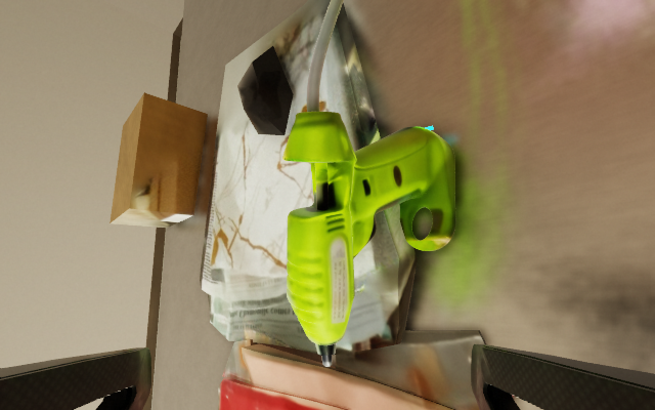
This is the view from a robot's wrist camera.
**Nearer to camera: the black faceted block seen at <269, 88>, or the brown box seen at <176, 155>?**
The closer one is the black faceted block.

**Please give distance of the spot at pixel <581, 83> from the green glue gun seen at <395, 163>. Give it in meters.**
I get 0.123 m.

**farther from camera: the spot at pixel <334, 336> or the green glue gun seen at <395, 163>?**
The green glue gun seen at <395, 163> is the more distant one.

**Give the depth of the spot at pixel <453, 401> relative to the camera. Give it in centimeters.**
The spot at pixel <453, 401> sits about 22.1 cm away.

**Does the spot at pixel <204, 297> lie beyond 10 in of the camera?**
Yes

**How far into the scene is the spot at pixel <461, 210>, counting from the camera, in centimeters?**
Estimated at 23.9 cm.

